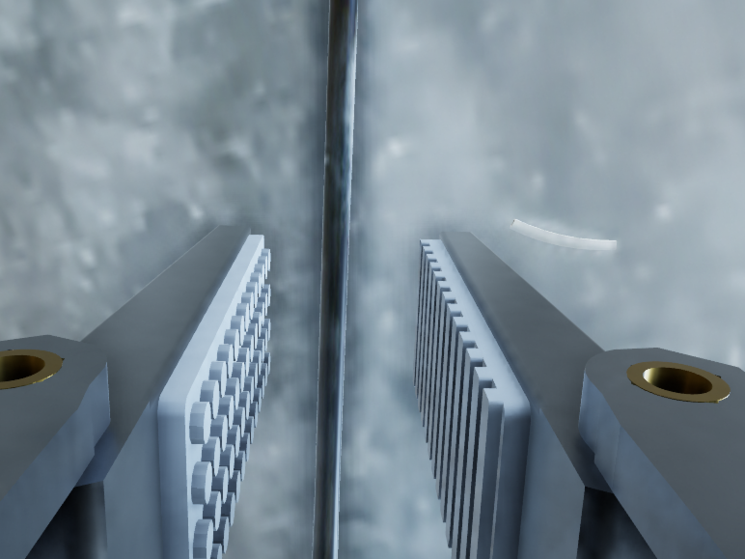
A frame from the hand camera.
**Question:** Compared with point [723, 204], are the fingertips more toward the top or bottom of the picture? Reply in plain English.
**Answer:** The fingertips are nearer the bottom of the picture than point [723, 204].

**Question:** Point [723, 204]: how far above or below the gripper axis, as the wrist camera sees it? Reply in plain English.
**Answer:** Shift 0.012m up to line up.

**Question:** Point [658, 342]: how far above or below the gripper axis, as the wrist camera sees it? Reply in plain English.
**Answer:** Shift 0.011m down to line up.

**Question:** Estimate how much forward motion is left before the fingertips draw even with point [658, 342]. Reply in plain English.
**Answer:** Still 0.016m.

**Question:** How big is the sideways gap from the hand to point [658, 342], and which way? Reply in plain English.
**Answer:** 0.054m right, roughly.

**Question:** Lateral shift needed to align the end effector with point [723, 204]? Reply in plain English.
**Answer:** About 0.062m right, I think.

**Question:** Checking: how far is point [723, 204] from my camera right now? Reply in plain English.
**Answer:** Somewhere near 0.121m.

